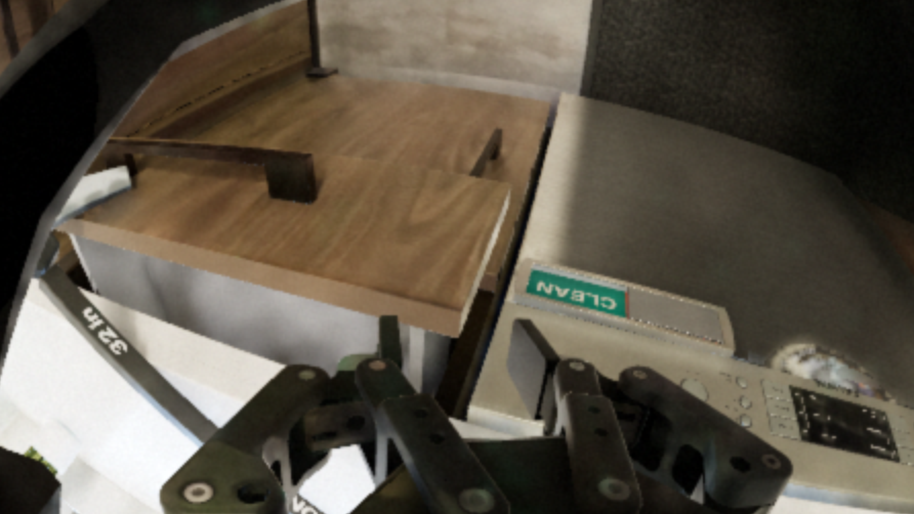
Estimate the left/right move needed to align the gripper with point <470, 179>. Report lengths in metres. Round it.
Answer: 0.04 metres to the right.
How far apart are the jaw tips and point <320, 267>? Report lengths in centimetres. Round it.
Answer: 11 centimetres.
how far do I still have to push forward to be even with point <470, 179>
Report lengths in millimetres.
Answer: 191 millimetres.
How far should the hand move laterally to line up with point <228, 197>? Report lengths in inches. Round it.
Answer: 5 inches to the left.
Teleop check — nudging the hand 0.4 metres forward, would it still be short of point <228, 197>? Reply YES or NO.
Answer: NO.
